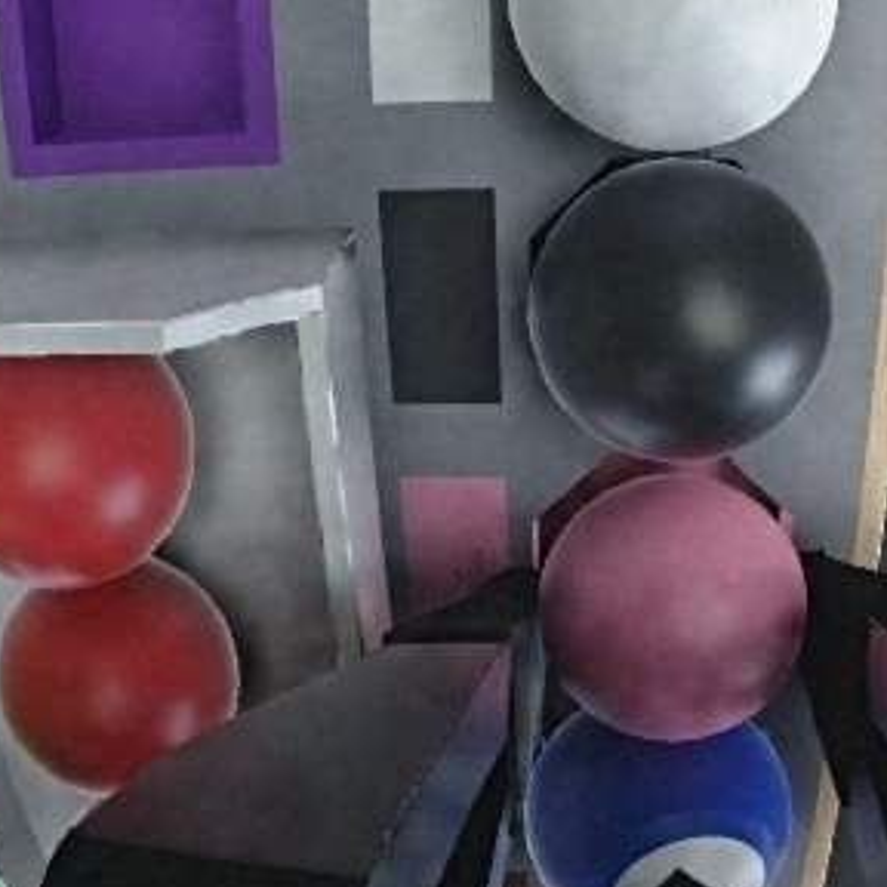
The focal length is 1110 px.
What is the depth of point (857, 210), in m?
0.11
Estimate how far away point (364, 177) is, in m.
0.11
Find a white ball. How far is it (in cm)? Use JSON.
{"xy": [700, 35], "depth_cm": 8.5}
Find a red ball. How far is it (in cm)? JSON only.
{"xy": [112, 460], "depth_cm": 9.9}
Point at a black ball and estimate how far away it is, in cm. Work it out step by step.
Location: (635, 287)
Edge pixels: (530, 309), (833, 309)
Span in pixels = 833 − 530 = 303 px
True span ≈ 2.8 cm
Distance = focal length × true span ÷ span in pixels = 1110 × 2.8 ÷ 303 = 10.3 cm
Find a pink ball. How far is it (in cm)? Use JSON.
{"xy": [712, 642], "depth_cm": 10.7}
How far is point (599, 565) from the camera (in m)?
0.11
